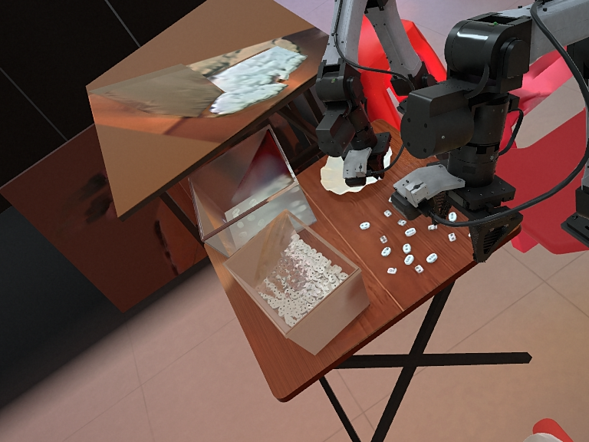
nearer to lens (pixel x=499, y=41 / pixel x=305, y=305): pixel x=499, y=41
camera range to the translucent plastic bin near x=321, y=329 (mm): 1129
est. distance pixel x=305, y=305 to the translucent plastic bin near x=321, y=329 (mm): 108
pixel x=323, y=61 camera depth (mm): 1184
